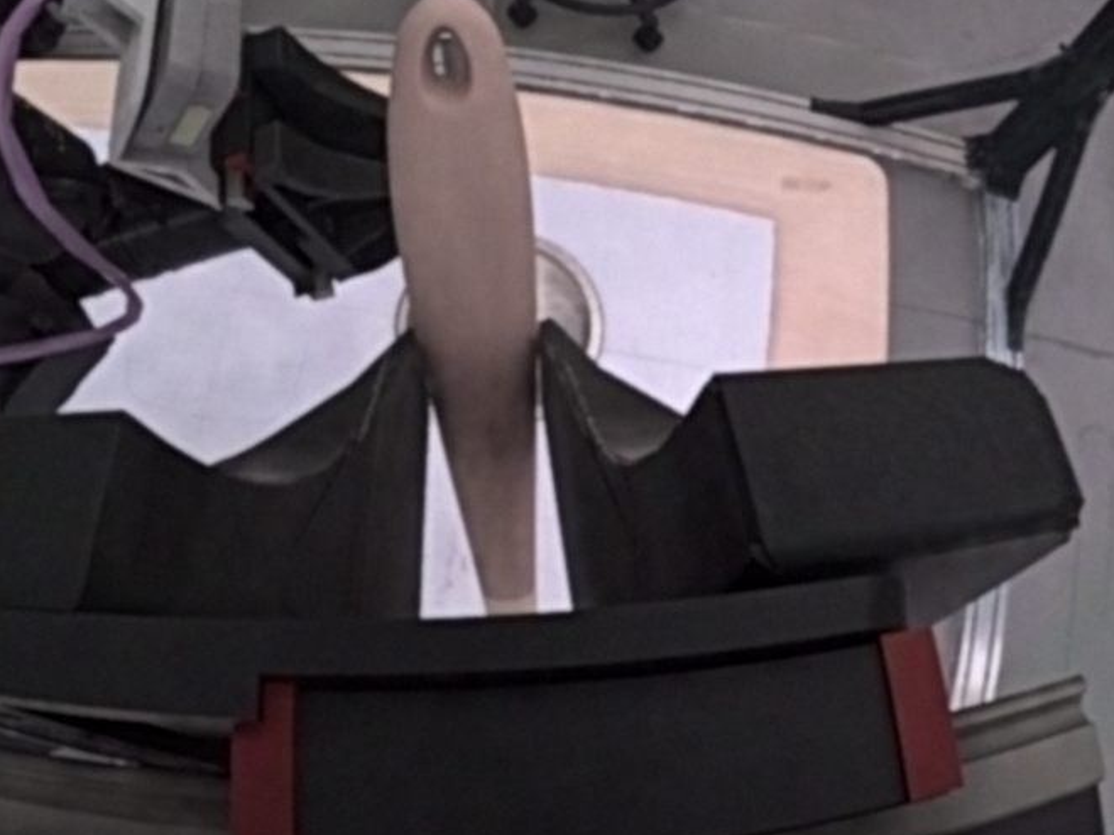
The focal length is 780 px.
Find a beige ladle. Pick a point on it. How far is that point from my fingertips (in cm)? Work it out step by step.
Where the fingertips would meet: pixel (476, 316), depth ≈ 14.5 cm
Beige ladle: pixel (452, 227), depth ≈ 12.2 cm
Forward = object depth - fingertip depth = 12.2 - 14.5 = -2.3 cm
Right of the fingertips ≈ -0.2 cm
Down from the fingertips ≈ -1.3 cm
Distance = sqrt(forward^2 + right^2 + down^2) = sqrt((-2.3)^2 + (-0.2)^2 + (-1.3)^2) = 2.6 cm
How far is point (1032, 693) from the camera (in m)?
0.034
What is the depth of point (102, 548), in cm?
3.3
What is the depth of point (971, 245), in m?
1.287
